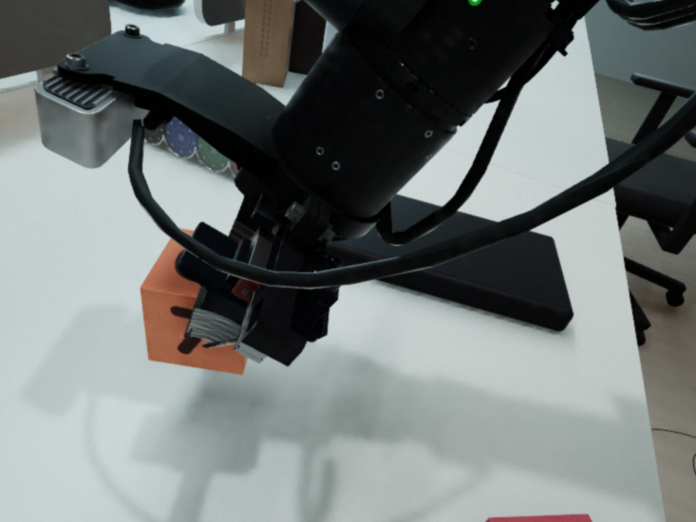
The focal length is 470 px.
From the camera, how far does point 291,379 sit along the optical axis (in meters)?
0.303

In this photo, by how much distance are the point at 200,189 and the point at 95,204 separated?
9.2 centimetres

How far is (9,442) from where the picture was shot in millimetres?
240

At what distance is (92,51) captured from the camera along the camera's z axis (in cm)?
17.1

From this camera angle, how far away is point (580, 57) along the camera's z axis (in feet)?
4.592

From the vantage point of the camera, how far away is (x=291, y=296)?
0.156m

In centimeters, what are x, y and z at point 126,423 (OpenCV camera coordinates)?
(-12.1, 8.9, 25.9)

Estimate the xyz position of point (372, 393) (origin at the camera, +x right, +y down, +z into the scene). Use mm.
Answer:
(16, 86, 306)

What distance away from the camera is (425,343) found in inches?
13.81

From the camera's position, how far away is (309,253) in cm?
18.3

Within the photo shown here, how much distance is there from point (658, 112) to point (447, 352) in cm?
175.5

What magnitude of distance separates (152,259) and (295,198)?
23.1 centimetres

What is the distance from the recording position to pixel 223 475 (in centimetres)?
24.7

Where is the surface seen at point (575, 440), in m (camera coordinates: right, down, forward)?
(0.148, 0.117, 0.306)

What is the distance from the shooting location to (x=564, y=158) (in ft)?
2.326

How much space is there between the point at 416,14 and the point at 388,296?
0.263 meters

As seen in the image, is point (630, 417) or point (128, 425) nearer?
point (128, 425)

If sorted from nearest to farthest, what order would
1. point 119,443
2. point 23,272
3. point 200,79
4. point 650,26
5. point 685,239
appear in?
1. point 650,26
2. point 200,79
3. point 119,443
4. point 23,272
5. point 685,239

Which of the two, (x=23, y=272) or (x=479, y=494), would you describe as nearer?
(x=479, y=494)

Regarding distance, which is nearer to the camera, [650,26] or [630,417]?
[650,26]

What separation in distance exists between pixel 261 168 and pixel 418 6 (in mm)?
76

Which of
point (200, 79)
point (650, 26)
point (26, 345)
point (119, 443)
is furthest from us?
point (26, 345)

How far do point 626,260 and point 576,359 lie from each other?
1662 millimetres
